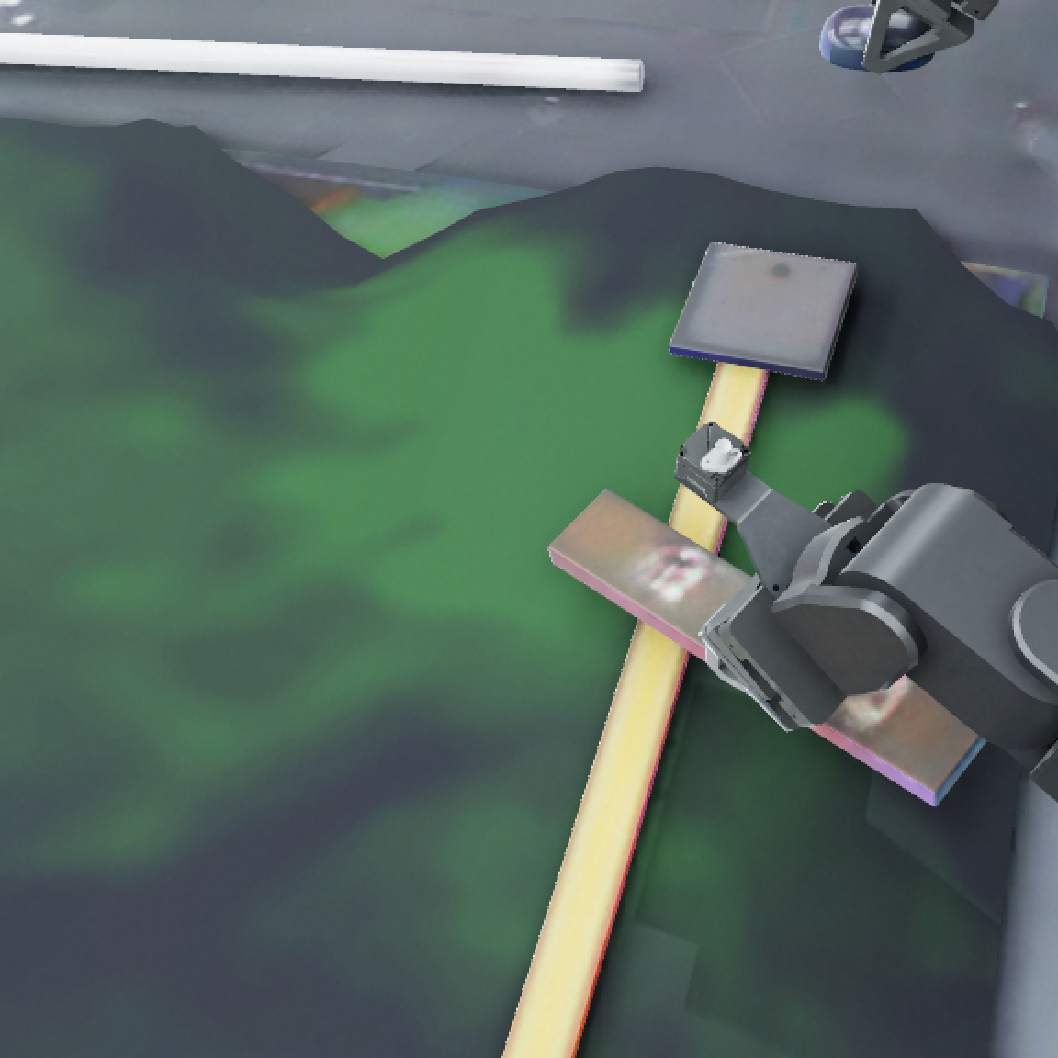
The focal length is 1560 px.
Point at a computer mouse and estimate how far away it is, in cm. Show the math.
Pixel: (834, 48)
Edges: (843, 67), (849, 5)
Apparent size = sqrt((849 - 843)**2 + (67 - 5)**2) = 62 px
Real size ~ 4.4 cm
Depth = focal length * real size / apparent size = 1560 * 4.4 / 62 = 110.7 cm
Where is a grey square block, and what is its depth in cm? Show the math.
Pixel: (754, 322)
Edges: (688, 295), (843, 322)
Apparent size = sqrt((843 - 688)**2 + (322 - 295)**2) = 157 px
Real size ~ 10.1 cm
Depth = focal length * real size / apparent size = 1560 * 10.1 / 157 = 100.4 cm
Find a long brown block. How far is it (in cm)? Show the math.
Pixel: (618, 542)
Edges: (624, 607), (672, 529)
Apparent size = sqrt((672 - 624)**2 + (607 - 529)**2) = 92 px
Real size ~ 5.3 cm
Depth = focal length * real size / apparent size = 1560 * 5.3 / 92 = 89.9 cm
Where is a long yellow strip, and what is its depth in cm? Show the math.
Pixel: (564, 981)
Edges: (569, 838), (631, 857)
Apparent size = sqrt((631 - 569)**2 + (857 - 838)**2) = 65 px
Real size ~ 3.4 cm
Depth = focal length * real size / apparent size = 1560 * 3.4 / 65 = 81.6 cm
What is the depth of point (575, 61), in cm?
115.0
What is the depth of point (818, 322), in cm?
98.3
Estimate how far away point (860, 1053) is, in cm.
73.4
